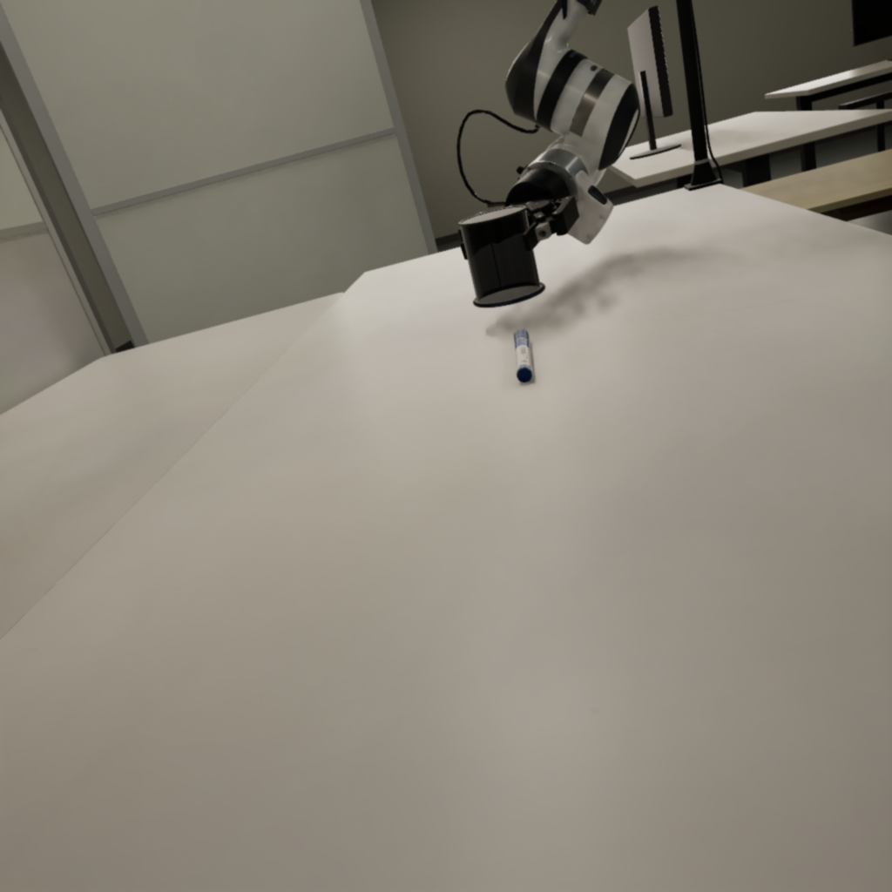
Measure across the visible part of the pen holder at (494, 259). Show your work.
Physical span: about 11.8 cm
Edge pixels: (489, 211), (511, 303)
Apparent span = sqrt((511 - 489)^2 + (303 - 211)^2) = 95 px
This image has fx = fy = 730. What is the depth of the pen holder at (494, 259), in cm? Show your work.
Depth = focal length * physical span / apparent span = 730 * 11.8 / 95 = 90.7 cm
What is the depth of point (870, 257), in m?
0.775
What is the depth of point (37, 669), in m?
0.456
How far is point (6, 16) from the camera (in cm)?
160.6
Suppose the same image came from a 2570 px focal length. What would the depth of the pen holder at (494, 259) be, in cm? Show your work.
Depth = focal length * physical span / apparent span = 2570 * 11.8 / 95 = 319.2 cm
